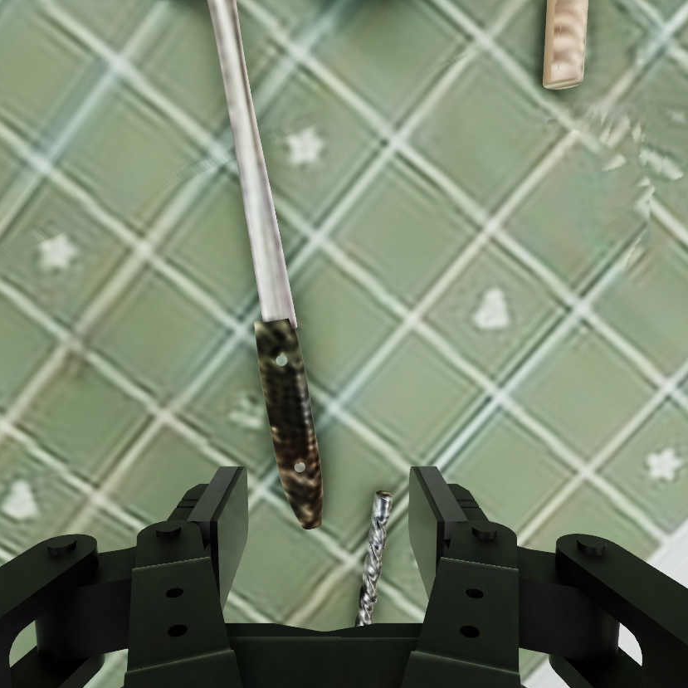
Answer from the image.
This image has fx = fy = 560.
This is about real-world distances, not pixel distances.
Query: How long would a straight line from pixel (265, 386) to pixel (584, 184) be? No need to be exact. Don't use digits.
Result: six inches
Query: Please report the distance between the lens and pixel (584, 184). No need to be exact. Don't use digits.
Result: nine inches
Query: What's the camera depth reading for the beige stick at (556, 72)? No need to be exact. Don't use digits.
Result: eight inches
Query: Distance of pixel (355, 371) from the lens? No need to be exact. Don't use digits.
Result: nine inches
